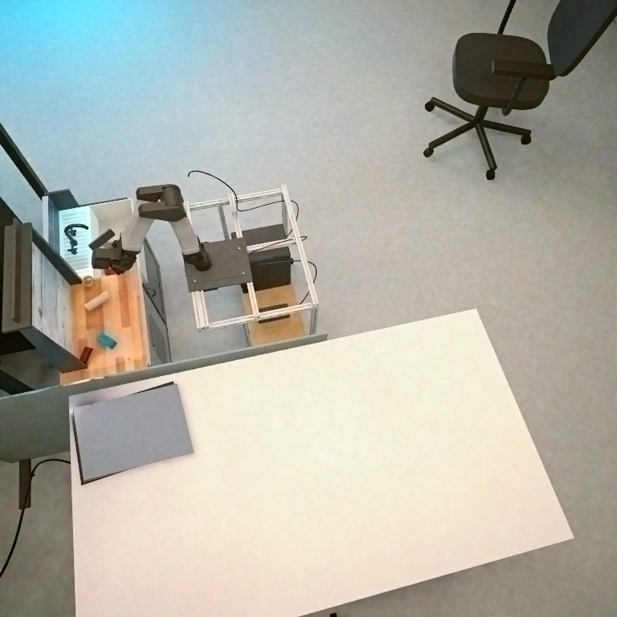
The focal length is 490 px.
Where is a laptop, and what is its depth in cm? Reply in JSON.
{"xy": [121, 426], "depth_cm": 140.6}
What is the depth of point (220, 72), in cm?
307.6
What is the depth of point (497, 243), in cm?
257.0
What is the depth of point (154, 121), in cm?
288.3
